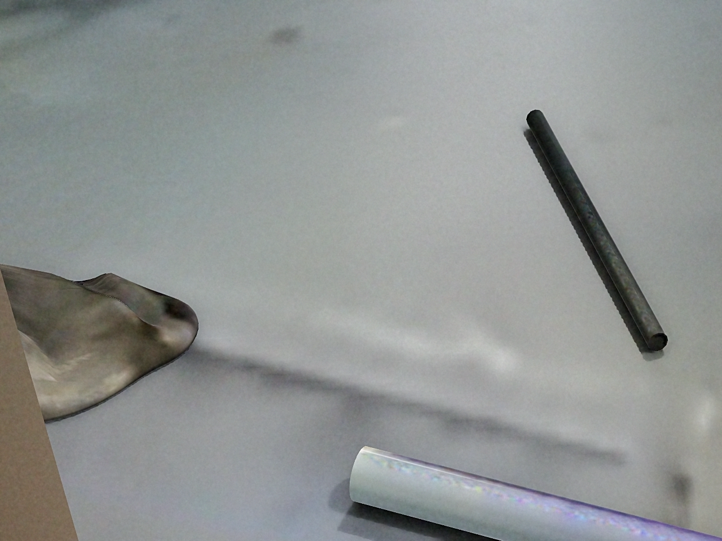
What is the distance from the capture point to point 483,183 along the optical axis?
3.450ft

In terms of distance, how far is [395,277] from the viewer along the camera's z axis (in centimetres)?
99.2

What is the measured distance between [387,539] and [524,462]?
0.070m

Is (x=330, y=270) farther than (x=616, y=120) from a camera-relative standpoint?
No

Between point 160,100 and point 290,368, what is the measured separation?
23.1 cm

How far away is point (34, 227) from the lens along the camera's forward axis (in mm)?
1033

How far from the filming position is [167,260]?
3.307 feet

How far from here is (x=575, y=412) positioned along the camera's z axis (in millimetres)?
912

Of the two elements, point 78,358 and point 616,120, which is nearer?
point 78,358

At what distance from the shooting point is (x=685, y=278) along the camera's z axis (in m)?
0.985

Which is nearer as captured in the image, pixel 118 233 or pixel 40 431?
pixel 40 431

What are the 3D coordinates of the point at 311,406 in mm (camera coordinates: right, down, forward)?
(-20, 56, 920)

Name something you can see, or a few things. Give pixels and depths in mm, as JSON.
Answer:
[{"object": "black rod", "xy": [595, 221], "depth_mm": 1006}]

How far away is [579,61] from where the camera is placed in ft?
3.741

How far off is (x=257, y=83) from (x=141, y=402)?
0.845 ft

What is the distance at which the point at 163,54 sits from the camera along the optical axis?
1.159 metres

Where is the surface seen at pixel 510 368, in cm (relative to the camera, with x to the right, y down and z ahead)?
(6.2, 4.1, 93.7)

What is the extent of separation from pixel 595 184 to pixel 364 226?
0.113 metres
